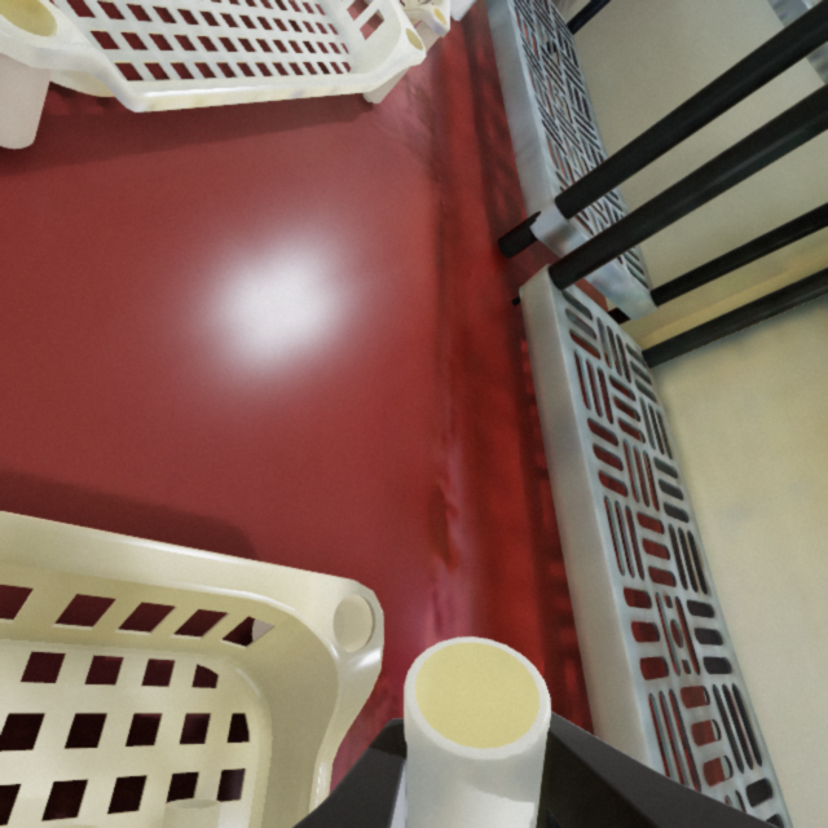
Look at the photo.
**Operator check: the white basket near column 73, row 60 left or right of TCP?**
Left

**Operator check: the grey shoe rack near column 736, row 83 left or right of TCP?**
Right

**What is the depth gap between the gripper fingertips and the white basket near column 73, row 60, along the approach direction only?**
9.0 centimeters

**Tell me the up/down offset of the grey shoe rack near column 736, row 83 relative to the end effector's line of sight in the wrist image.**
Up by 26.8 centimeters

**Estimate how much forward motion is left before the fingertips come level with the grey shoe rack near column 736, row 83.**
26.2 centimeters

